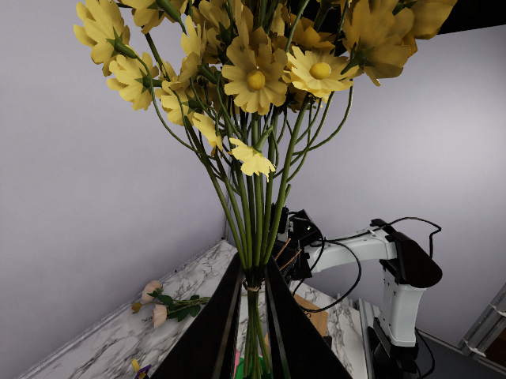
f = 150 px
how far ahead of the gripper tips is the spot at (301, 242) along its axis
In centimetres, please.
18.6 cm
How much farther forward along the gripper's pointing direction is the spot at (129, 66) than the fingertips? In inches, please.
0.4 in
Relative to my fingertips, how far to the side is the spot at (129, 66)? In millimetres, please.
48 mm left
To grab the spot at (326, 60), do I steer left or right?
right
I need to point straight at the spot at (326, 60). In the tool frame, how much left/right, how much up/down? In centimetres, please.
2.6 cm right, then 10.0 cm up
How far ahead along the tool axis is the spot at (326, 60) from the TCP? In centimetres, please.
0.5 cm
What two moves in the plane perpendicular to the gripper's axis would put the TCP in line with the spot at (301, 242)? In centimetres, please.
11.1 cm right, then 18.6 cm down
